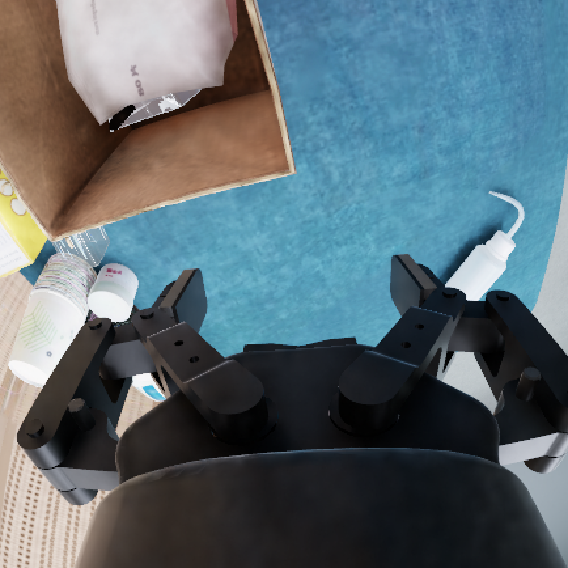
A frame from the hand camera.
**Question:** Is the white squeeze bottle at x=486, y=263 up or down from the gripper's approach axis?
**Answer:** To aim directly at the white squeeze bottle at x=486, y=263, the end effector must shift, in its own frame, down.

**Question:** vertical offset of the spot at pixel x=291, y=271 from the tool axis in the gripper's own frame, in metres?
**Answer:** The TCP, moving up or down in the gripper frame to center on the spot at pixel x=291, y=271, needs to go 0.09 meters down.

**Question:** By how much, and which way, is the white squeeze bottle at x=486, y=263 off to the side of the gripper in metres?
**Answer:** Roughly 0.23 meters to the right for the white squeeze bottle at x=486, y=263.

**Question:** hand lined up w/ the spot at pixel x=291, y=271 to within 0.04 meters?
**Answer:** No

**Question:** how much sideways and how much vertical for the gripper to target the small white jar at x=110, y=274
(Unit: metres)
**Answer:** Translate 0.20 meters to the left and 0.08 meters down.

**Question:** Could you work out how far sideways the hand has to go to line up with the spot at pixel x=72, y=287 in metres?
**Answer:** Probably 0.24 meters to the left.

